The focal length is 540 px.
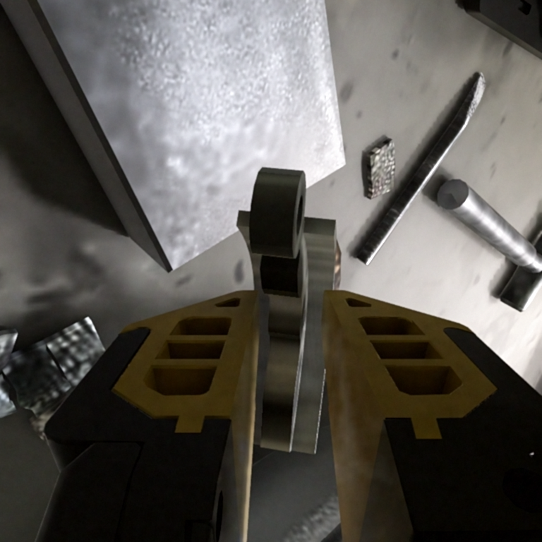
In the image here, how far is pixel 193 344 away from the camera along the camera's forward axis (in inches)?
3.98

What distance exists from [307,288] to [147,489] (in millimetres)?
84

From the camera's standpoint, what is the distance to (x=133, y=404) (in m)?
0.079

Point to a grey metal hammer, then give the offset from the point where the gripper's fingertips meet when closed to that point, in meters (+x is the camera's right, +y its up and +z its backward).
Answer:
(502, 237), offset (0.165, 0.034, -0.260)

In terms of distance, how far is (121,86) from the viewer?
6.11 inches

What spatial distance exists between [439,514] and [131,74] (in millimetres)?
139

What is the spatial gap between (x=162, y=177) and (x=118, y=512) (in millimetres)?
133

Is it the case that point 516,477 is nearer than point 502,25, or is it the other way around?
point 516,477

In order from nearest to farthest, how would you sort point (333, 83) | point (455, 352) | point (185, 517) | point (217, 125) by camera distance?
point (185, 517), point (455, 352), point (217, 125), point (333, 83)

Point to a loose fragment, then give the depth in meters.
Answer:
[33, 382], 0.218 meters

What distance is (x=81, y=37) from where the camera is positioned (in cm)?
14.2

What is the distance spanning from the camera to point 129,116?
6.33 inches

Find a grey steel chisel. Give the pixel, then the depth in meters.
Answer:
(424, 168), 0.322 meters

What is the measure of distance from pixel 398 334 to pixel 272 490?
212mm

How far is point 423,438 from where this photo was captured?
0.237ft

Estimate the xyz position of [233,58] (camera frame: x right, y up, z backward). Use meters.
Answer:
(-0.012, 0.068, -0.174)

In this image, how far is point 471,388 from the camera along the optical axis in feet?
0.272

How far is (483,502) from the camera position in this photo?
6.5cm

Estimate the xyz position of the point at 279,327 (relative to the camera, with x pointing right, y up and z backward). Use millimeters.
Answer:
(2, -14, -133)

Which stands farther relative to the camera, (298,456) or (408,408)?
(298,456)
